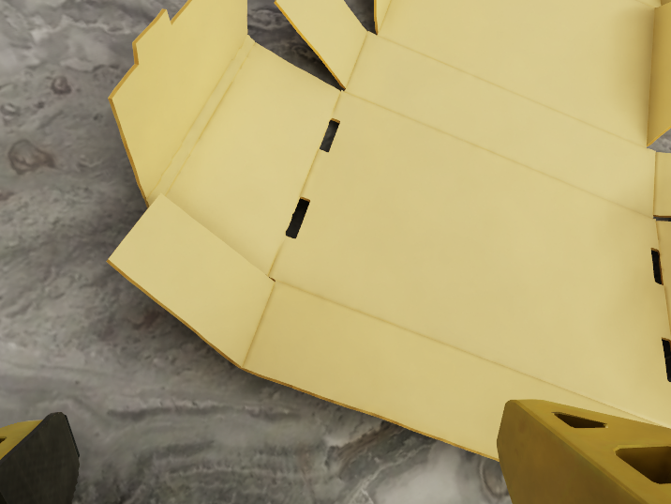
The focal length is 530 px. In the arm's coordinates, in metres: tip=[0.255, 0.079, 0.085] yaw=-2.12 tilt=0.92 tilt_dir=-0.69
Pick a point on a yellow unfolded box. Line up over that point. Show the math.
Yellow unfolded box: at (504, 204)
Where the gripper would land: (247, 460)
Gap right in the picture ≈ 0.106 m
Gap up in the picture ≈ 0.095 m
Picture right, in the arm's axes = (cos(yaw), sin(yaw)) = (cos(-2.12), sin(-2.12)) = (-0.522, -0.853)
Picture up, in the arm's axes = (-sin(yaw), cos(yaw)) = (0.853, -0.522)
Move = gap right × picture right + gap up × picture up = 0.106 × (-0.522, -0.853) + 0.095 × (0.853, -0.522) = (0.026, -0.140) m
Goal = tip + move = (0.255, 0.079) + (0.026, -0.140) = (0.281, -0.061) m
Length of the move = √(0.026² + (-0.140)²) = 0.142 m
Lined up before moving (within 0.02 m)? 0.142 ≥ 0.02, so no
